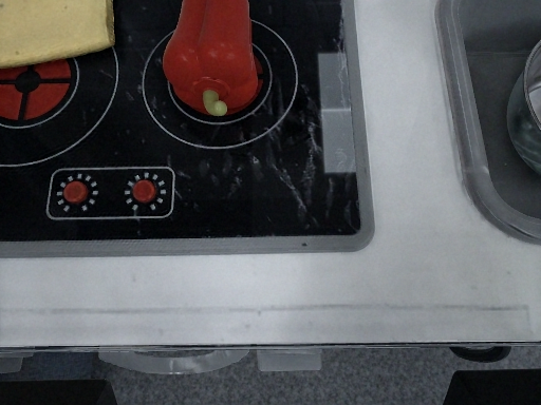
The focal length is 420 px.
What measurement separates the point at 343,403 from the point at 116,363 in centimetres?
56.0

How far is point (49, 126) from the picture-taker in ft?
0.780

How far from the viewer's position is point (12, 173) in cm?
22.9

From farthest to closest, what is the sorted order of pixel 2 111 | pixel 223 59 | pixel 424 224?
pixel 2 111
pixel 424 224
pixel 223 59

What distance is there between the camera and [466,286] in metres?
0.209

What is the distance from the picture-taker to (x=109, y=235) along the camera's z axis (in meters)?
0.217

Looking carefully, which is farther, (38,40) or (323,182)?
(38,40)

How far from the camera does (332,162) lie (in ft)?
0.745

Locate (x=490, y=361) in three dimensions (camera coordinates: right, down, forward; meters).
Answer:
(0.147, 0.106, 0.279)

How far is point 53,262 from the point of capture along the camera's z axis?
21.7 centimetres

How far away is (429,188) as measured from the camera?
8.89 inches

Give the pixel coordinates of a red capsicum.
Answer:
(205, 70)

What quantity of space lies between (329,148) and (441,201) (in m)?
0.066

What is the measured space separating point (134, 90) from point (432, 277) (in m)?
0.194

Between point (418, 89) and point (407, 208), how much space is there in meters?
0.074

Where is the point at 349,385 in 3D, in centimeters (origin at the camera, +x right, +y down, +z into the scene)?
(14.7, 34.3, 78.3)

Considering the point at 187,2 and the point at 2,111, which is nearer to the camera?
the point at 187,2

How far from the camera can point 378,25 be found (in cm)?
26.0
